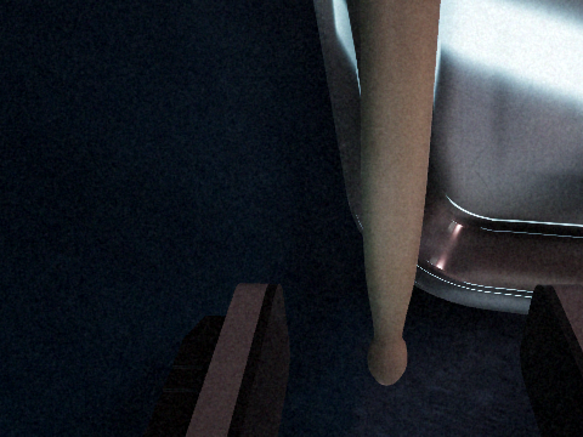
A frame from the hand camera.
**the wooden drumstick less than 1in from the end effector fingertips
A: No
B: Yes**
A

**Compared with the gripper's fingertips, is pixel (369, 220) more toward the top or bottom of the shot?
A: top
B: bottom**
A

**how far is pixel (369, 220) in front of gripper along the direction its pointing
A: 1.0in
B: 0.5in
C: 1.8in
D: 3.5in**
C

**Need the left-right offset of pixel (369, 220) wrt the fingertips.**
left: 0.3in

